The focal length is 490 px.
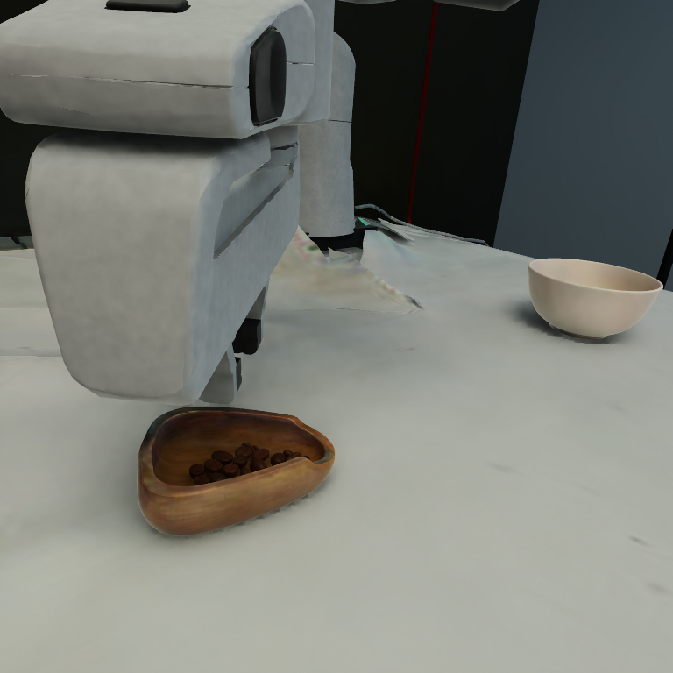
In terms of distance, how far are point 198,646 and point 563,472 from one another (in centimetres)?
20.8

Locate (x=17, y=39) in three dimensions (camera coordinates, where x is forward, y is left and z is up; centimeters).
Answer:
(11.5, 7.5, 6.9)

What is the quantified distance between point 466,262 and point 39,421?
23.81 inches

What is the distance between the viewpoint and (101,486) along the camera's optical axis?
0.796 ft

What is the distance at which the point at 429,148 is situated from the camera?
1.226 m

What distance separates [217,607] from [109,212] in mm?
148

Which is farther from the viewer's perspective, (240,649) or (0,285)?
(0,285)

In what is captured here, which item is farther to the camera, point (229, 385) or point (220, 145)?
point (229, 385)

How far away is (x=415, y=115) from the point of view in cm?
115.8

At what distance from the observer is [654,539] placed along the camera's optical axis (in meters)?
0.234

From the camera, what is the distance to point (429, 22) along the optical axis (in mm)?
1093

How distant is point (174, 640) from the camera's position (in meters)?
0.174

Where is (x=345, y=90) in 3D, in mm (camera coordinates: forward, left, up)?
(604, -11, 301)

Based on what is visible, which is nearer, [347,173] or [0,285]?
[0,285]

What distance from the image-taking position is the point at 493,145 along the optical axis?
1.386 meters

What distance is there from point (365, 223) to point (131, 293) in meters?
0.620

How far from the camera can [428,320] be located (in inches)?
19.46
